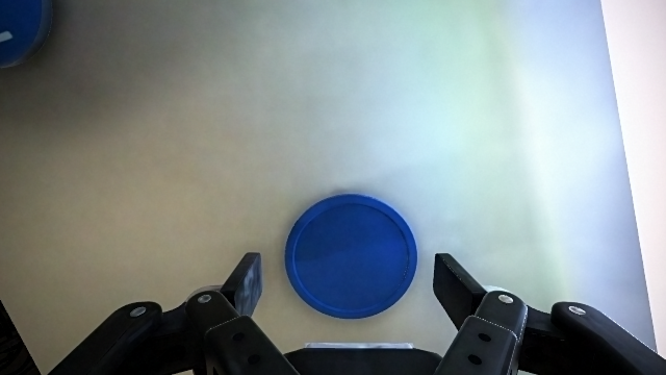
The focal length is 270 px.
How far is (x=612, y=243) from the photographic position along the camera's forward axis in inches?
6.03

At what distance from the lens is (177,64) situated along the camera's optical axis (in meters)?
0.138

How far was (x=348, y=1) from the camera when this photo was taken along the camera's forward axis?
13.1 cm

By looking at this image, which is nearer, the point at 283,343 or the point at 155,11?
the point at 155,11

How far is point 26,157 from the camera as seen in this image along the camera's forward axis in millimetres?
148

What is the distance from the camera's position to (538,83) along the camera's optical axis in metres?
0.137

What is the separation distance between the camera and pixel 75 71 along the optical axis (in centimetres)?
13.9

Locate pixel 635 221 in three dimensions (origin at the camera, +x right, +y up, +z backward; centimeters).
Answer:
(16.9, -1.9, -15.1)

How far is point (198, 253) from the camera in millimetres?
157

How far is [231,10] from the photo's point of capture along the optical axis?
0.435 ft

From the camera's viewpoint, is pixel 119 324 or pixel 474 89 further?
pixel 474 89

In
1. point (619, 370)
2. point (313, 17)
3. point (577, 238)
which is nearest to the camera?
point (619, 370)

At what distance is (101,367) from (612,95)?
0.231 meters

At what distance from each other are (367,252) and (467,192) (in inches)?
2.55

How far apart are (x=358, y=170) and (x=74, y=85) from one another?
0.509 feet

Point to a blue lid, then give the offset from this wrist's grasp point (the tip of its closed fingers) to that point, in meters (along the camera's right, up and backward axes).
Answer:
(372, 265), offset (0.015, -0.004, -0.006)

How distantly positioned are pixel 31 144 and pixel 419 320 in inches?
9.51

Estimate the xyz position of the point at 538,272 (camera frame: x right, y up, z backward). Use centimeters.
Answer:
(12.0, -5.0, -15.7)
